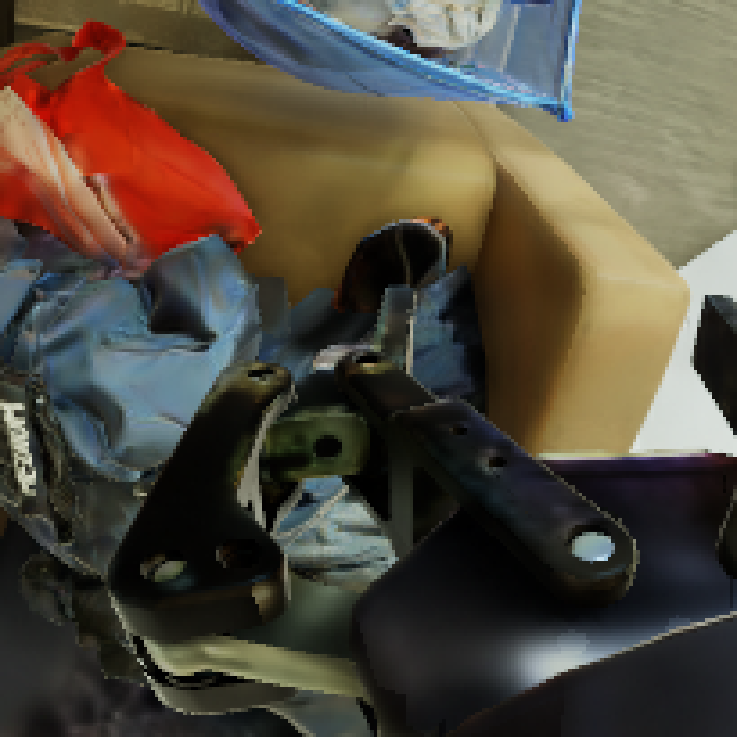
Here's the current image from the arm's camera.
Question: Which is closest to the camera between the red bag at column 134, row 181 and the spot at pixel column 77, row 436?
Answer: the spot at pixel column 77, row 436

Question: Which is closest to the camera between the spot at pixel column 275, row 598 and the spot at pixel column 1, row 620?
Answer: the spot at pixel column 275, row 598

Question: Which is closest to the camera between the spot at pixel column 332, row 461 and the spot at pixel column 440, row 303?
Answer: the spot at pixel column 332, row 461

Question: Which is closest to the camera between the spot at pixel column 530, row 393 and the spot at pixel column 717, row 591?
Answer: the spot at pixel column 717, row 591

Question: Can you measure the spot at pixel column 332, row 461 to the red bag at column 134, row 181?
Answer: about 20.6 inches

